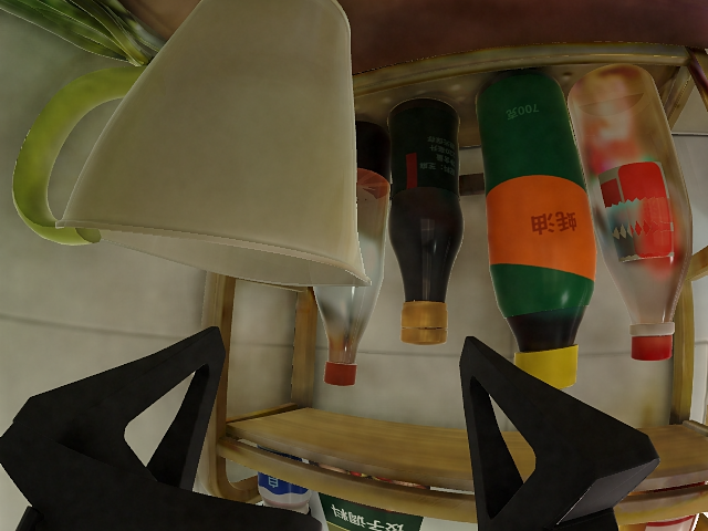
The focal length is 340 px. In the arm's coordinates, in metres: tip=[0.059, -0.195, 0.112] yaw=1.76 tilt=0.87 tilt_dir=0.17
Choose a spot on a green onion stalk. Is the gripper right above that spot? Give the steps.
Green onion stalk: pixel (151, 39)
Spot straight below the gripper: (344, 266)
Gap right in the picture ≈ -0.146 m
Gap up in the picture ≈ -0.006 m, after correcting for the viewing angle (in raw pixels, the point is above the landing spot)
Picture right, in the arm's axes = (cos(yaw), sin(yaw)) = (cos(1.76), sin(1.76)) = (-0.188, 0.982)
Picture up, in the arm's axes = (-sin(yaw), cos(yaw)) = (-0.982, -0.188)
Move = gap right * picture right + gap up * picture up = -0.146 * (-0.188, 0.982) + (-0.006) * (-0.982, -0.188) = (0.033, -0.142) m
New position = tip + move = (0.059, -0.195) + (0.033, -0.142) = (0.092, -0.337) m
Length of the move = sqrt(0.033^2 + (-0.142)^2) = 0.146 m
Lined up (within 0.02 m)? 0.146 >= 0.02, so no
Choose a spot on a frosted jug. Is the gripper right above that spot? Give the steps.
Frosted jug: pixel (247, 183)
Spot straight below the gripper: (344, 266)
Gap right in the picture ≈ -0.031 m
Gap up in the picture ≈ 0.030 m
Picture right, in the arm's axes = (cos(yaw), sin(yaw)) = (cos(1.76), sin(1.76)) = (-0.188, 0.982)
Picture up, in the arm's axes = (-sin(yaw), cos(yaw)) = (-0.982, -0.188)
Move = gap right * picture right + gap up * picture up = -0.031 * (-0.188, 0.982) + 0.030 * (-0.982, -0.188) = (-0.024, -0.036) m
New position = tip + move = (0.059, -0.195) + (-0.024, -0.036) = (0.035, -0.231) m
Length of the move = sqrt((-0.024)^2 + (-0.036)^2) = 0.043 m
Lined up (within 0.02 m)? 0.043 >= 0.02, so no
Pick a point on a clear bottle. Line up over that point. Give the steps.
Clear bottle: pixel (613, 156)
Spot straight below the gripper: (344, 266)
Gap right in the picture ≈ 0.174 m
Gap up in the picture ≈ -0.042 m, after correcting for the viewing angle (in raw pixels, the point is above the landing spot)
Picture right, in the arm's axes = (cos(yaw), sin(yaw)) = (cos(1.76), sin(1.76)) = (-0.188, 0.982)
Picture up, in the arm's axes = (-sin(yaw), cos(yaw)) = (-0.982, -0.188)
Move = gap right * picture right + gap up * picture up = 0.174 * (-0.188, 0.982) + (-0.042) * (-0.982, -0.188) = (0.009, 0.179) m
New position = tip + move = (0.059, -0.195) + (0.009, 0.179) = (0.068, -0.016) m
Length of the move = sqrt(0.009^2 + 0.179^2) = 0.179 m
Lined up before the move (within 0.02 m)? 0.179 >= 0.02, so no
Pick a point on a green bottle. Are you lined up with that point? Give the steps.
Green bottle: pixel (540, 212)
Spot straight below the gripper: (344, 266)
Gap right in the picture ≈ 0.116 m
Gap up in the picture ≈ -0.061 m, after correcting for the viewing angle (in raw pixels, the point is above the landing spot)
Picture right, in the arm's axes = (cos(yaw), sin(yaw)) = (cos(1.76), sin(1.76)) = (-0.188, 0.982)
Picture up, in the arm's axes = (-sin(yaw), cos(yaw)) = (-0.982, -0.188)
Move = gap right * picture right + gap up * picture up = 0.116 * (-0.188, 0.982) + (-0.061) * (-0.982, -0.188) = (0.038, 0.125) m
New position = tip + move = (0.059, -0.195) + (0.038, 0.125) = (0.097, -0.070) m
Length of the move = sqrt(0.038^2 + 0.125^2) = 0.131 m
Lined up (within 0.02 m)? 0.131 >= 0.02, so no
